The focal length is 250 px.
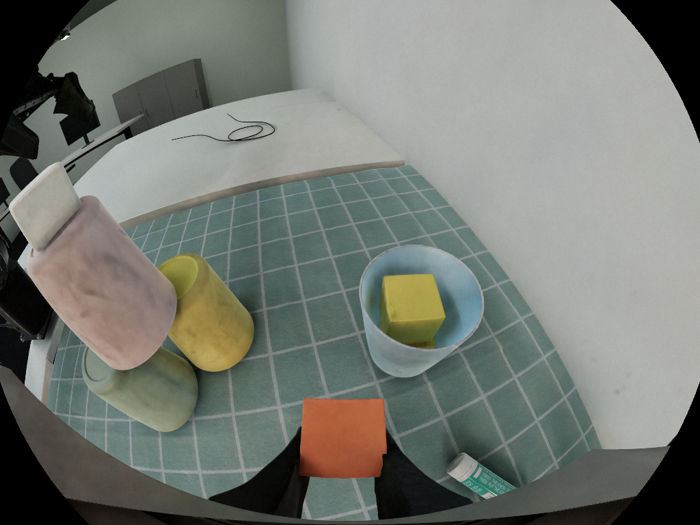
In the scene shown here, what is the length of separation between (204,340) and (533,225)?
11.92 inches

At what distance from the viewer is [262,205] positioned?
346 mm

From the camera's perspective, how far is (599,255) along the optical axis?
0.133m

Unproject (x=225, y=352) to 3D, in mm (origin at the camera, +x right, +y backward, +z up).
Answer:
(-99, -177, -71)

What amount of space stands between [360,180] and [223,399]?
345mm

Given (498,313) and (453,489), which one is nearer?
(453,489)

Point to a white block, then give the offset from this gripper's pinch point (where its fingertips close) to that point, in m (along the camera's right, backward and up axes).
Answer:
[69,202], offset (-0.125, 0.043, 0.117)

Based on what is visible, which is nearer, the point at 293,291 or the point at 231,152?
the point at 293,291

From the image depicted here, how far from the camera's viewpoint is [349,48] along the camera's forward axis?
547mm

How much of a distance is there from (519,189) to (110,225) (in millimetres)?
320

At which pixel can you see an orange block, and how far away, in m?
[341, 453], 0.081 m

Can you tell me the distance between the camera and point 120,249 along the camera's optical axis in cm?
9.1

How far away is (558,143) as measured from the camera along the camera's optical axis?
0.148m

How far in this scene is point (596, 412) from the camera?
0.126 meters

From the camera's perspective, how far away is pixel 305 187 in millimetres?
375

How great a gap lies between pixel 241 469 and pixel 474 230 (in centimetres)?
35.2

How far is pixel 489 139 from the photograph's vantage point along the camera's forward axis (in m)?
0.230

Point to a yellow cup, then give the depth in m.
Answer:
[212, 325], 0.160 m

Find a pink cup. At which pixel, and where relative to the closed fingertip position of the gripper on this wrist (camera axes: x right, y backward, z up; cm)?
(99, 307), offset (-11.6, 2.8, 6.7)

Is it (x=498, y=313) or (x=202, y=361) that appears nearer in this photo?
(x=202, y=361)

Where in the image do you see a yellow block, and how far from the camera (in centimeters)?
[414,294], 15.2 centimeters

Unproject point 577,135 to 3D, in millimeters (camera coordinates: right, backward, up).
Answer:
(179, -125, 100)
